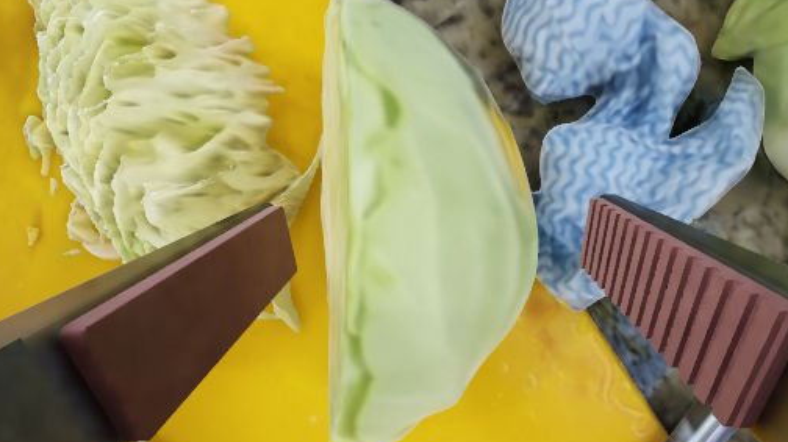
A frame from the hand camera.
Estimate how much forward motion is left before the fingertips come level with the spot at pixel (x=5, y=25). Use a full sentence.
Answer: The approach depth from the fingertips to the spot at pixel (x=5, y=25) is about 10.4cm.
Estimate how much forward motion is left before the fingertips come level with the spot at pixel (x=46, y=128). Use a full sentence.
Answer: The approach depth from the fingertips to the spot at pixel (x=46, y=128) is about 8.2cm.
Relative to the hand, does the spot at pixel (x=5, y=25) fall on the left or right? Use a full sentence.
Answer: Compared with the jaws, the spot at pixel (x=5, y=25) is off to the left.
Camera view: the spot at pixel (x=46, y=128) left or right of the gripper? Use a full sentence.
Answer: Aligning the TCP with the spot at pixel (x=46, y=128) requires a shift to the left.
